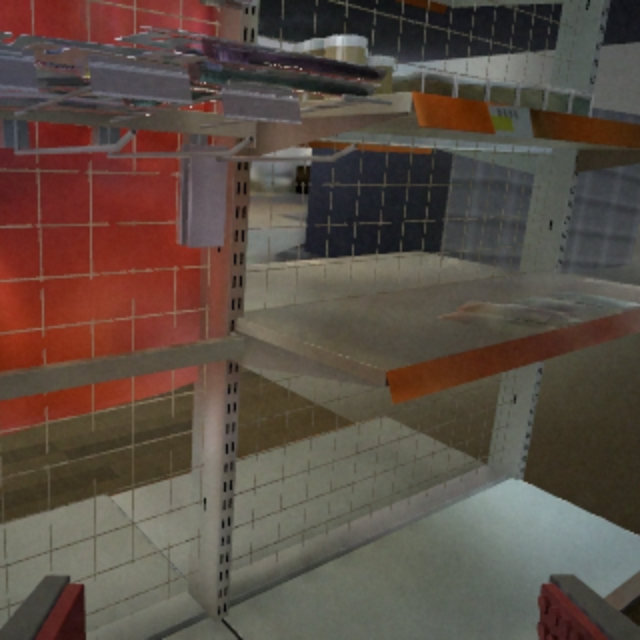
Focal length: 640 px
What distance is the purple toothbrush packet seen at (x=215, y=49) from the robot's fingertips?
The gap is 40.0 centimeters.
